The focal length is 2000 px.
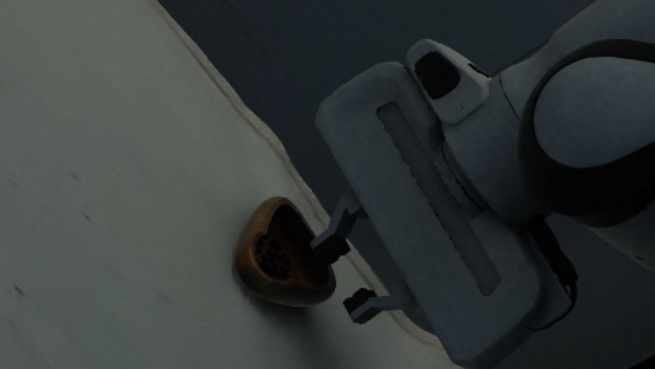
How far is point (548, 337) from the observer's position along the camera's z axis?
2.183m

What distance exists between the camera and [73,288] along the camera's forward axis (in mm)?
1077

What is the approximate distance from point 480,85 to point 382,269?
962 millimetres

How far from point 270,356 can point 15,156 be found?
23.2 centimetres

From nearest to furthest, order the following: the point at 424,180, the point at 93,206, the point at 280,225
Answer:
the point at 93,206, the point at 424,180, the point at 280,225

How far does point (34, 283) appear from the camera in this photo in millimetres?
1045

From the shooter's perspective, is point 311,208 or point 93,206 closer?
point 93,206

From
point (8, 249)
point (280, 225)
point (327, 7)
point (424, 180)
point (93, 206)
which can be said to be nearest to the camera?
point (8, 249)

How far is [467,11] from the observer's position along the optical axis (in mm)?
2000

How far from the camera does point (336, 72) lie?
204.4 centimetres

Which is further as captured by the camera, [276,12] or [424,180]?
[276,12]

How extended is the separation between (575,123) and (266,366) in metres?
0.281

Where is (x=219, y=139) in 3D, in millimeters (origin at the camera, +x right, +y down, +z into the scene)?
(-73, -30, 1347)

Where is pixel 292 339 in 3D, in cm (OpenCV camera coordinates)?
(-2.2, 10.0, 128.1)

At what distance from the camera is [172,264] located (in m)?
1.192

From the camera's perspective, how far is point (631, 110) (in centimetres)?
104.6

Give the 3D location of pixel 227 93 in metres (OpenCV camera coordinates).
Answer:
(-0.070, -0.063, 1.395)

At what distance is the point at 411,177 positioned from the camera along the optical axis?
48.81 inches

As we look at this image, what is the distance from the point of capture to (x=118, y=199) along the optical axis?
117.6 cm

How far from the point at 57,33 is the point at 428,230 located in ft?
0.845

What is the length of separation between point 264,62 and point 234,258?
80.1cm

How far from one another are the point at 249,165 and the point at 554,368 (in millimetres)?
920

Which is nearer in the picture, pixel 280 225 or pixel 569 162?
pixel 569 162
